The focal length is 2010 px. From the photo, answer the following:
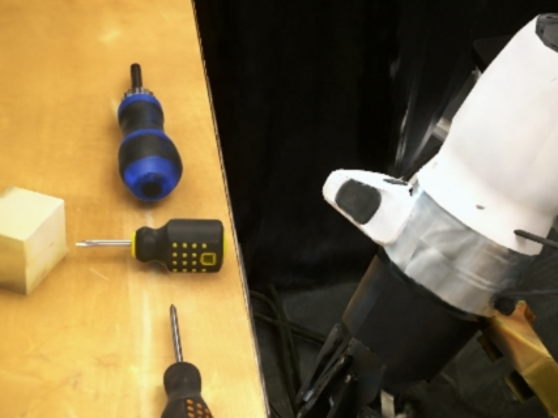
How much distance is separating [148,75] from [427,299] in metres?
0.41

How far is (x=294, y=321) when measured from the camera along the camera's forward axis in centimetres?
274.5

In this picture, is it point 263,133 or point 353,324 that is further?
point 263,133

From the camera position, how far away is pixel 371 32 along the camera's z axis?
271.9 centimetres

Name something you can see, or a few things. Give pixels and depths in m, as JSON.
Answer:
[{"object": "cream block", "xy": [28, 234], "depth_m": 1.277}]

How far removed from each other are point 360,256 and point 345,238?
0.109 feet

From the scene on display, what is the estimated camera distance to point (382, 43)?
2.74 m

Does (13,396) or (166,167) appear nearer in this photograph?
(13,396)

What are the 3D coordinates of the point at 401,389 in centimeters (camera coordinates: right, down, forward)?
(7.5, 11.0, 122.2)

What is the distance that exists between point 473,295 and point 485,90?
0.12 m

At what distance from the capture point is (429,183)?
1199mm

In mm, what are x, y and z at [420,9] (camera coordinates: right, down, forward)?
(198, -279, 2815)

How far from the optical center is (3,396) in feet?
3.98

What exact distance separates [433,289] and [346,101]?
5.149ft

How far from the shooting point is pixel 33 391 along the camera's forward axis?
121.7 cm

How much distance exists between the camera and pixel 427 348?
1.21m

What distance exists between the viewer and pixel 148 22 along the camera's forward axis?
1.61 meters

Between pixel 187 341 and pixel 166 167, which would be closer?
pixel 187 341
